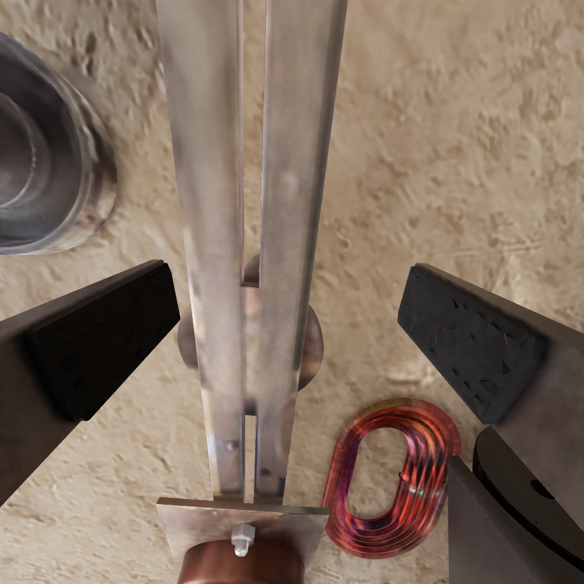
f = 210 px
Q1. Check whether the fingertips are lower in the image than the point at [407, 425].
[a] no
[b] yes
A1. [a] no

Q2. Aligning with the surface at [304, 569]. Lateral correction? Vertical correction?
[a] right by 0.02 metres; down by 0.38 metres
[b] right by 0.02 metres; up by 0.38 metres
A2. [a] right by 0.02 metres; down by 0.38 metres

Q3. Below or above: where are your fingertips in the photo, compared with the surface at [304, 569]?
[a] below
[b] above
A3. [b] above

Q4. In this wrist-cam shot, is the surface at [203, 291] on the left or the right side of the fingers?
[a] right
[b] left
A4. [b] left

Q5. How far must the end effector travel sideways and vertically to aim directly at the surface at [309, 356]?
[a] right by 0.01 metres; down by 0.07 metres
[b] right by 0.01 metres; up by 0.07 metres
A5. [a] right by 0.01 metres; down by 0.07 metres

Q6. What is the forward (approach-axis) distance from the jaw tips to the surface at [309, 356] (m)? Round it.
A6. 0.05 metres

